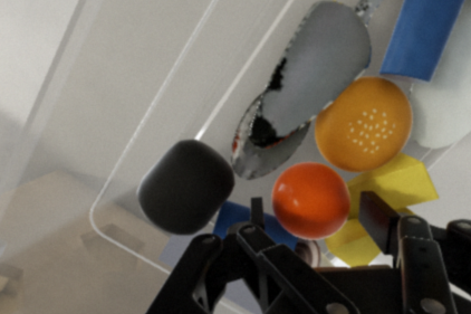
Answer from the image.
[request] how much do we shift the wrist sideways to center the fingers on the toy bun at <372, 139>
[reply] 3.8 cm to the right
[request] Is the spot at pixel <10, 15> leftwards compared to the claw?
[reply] Yes
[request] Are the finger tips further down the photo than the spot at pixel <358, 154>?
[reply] Yes
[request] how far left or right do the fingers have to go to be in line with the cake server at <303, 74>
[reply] 0.7 cm to the left
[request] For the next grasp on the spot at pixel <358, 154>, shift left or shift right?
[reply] Right
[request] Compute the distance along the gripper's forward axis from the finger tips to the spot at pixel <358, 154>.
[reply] 0.9 cm
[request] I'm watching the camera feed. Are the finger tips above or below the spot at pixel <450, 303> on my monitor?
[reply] Above
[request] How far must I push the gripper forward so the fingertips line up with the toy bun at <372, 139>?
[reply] 0.7 cm
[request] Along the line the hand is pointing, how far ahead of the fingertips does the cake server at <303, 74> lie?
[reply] 1.0 cm
